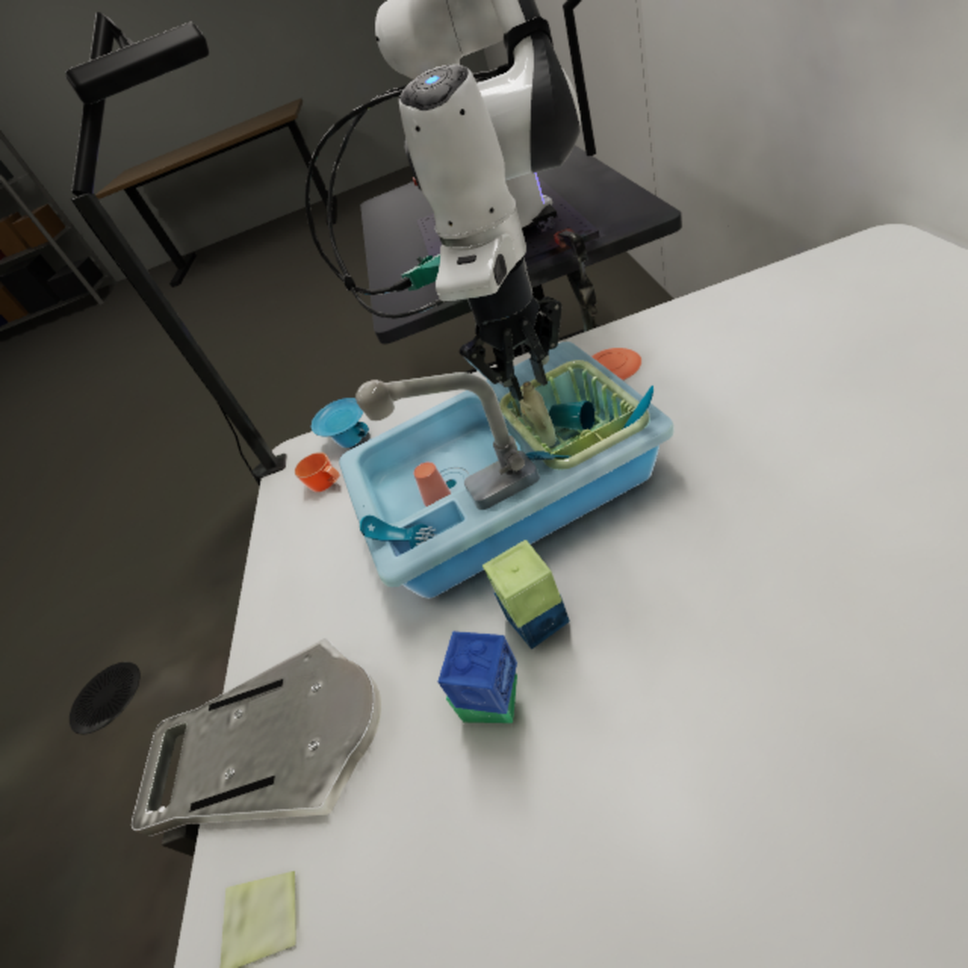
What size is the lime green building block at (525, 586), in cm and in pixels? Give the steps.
Physical span ≈ 7.5 cm
Opposite edges: (505, 552), (542, 614)
Apparent span = sqrt((542 - 505)^2 + (614 - 552)^2) = 72 px
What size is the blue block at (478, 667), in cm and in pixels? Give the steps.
Physical span ≈ 7.5 cm
Opposite edges: (470, 709), (485, 633)
Apparent span = sqrt((485 - 470)^2 + (709 - 633)^2) = 77 px
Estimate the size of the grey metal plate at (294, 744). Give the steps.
Physical span ≈ 28.9 cm
Opposite edges: (131, 826), (380, 698)
Apparent span = sqrt((380 - 131)^2 + (826 - 698)^2) = 280 px
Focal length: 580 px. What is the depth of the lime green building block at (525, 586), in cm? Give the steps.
Distance = focal length * physical span / apparent span = 580 * 7.5 / 72 = 60.4 cm
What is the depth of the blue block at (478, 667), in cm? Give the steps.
Distance = focal length * physical span / apparent span = 580 * 7.5 / 77 = 56.5 cm
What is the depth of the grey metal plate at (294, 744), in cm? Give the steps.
Distance = focal length * physical span / apparent span = 580 * 28.9 / 280 = 59.9 cm
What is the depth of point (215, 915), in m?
0.545
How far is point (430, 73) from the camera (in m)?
0.542
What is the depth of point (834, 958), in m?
0.405
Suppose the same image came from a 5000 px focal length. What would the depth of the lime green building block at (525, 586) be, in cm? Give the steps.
Distance = focal length * physical span / apparent span = 5000 * 7.5 / 72 = 520.8 cm
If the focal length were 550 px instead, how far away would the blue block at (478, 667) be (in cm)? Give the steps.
Distance = focal length * physical span / apparent span = 550 * 7.5 / 77 = 53.6 cm
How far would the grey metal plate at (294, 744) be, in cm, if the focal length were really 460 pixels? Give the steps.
Distance = focal length * physical span / apparent span = 460 * 28.9 / 280 = 47.5 cm
